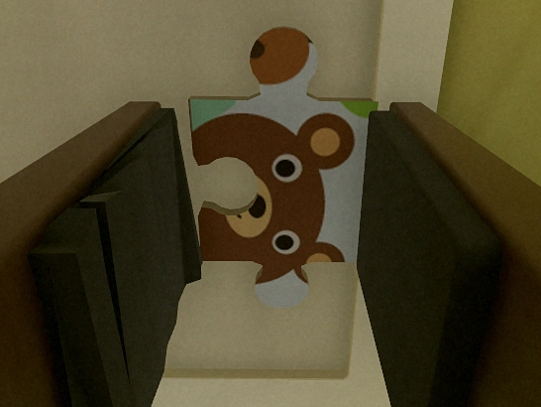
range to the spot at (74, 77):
7.3 cm
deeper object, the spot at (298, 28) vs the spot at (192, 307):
The spot at (192, 307)
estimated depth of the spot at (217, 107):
7.1 cm
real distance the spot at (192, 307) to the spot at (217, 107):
4.1 cm
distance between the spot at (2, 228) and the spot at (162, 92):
4.6 cm
